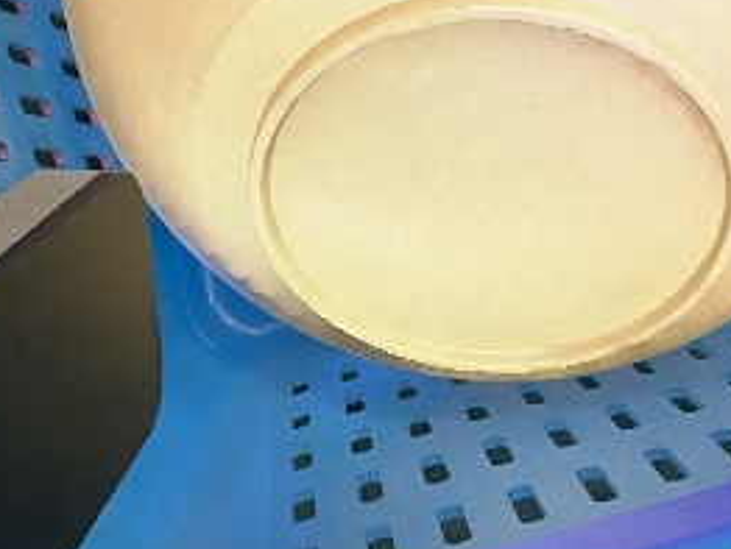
Estimate how far the surface at (x=467, y=140) sits to the left or right of the gripper tips. Tell me briefly.
Close to 9 millimeters left.
how far to the surface at (x=693, y=124) from the fingertips
Answer in a sentence.
That's about 29 millimeters.
What's the depth of the surface at (x=467, y=140) in this frame? Tell me briefly.
Maybe 122 millimeters.
In the picture from the camera on the wrist, what's the up/down difference between the surface at (x=467, y=140) and the gripper's direction line? Answer in a sentence.
Moving 5 millimeters up aligns it.
